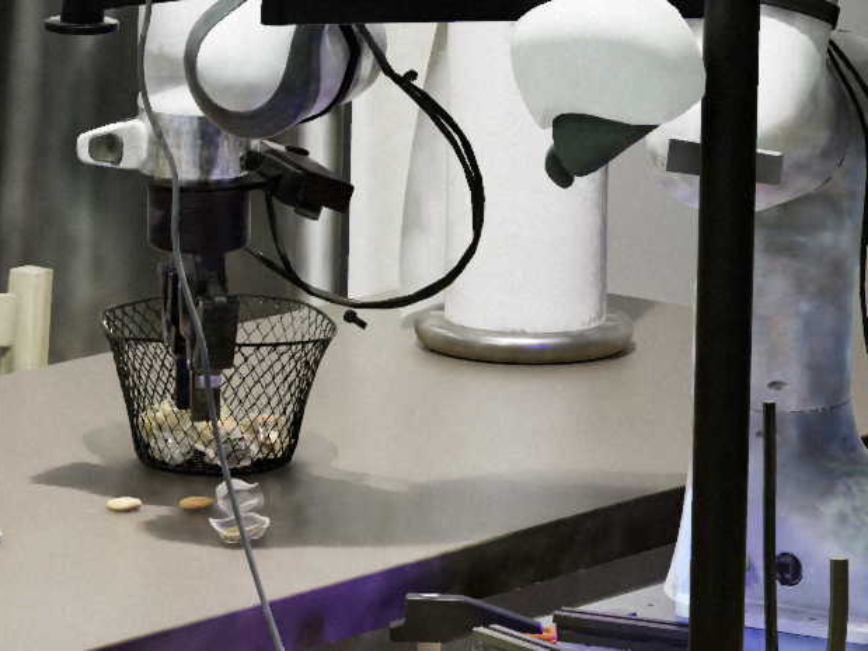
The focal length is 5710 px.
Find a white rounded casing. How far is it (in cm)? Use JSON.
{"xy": [651, 80], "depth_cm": 345.1}
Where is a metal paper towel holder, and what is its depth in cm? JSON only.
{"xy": [612, 337], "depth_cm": 470.9}
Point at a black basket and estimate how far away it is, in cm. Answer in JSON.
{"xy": [257, 469], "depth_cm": 428.2}
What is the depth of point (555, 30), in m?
3.470
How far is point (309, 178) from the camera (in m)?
4.095
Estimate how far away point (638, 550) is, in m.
4.232
